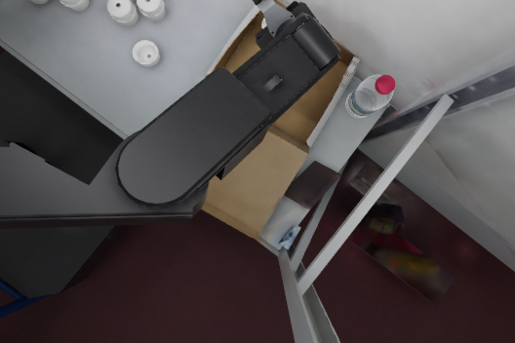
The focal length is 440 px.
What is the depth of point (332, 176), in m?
0.944
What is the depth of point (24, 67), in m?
1.356
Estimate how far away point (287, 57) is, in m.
0.547
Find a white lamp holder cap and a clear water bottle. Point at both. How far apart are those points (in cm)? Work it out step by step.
White lamp holder cap: pixel (129, 9), depth ≈ 86.8 cm
Clear water bottle: pixel (360, 100), depth ≈ 82.7 cm
Gap in the image plane ≈ 48.9 cm
Depth gap = 86.8 − 82.7 = 4.1 cm
Straight-line distance = √(gap in the image plane² + depth gap²) = √(48.9² + 4.1²) = 49.1 cm
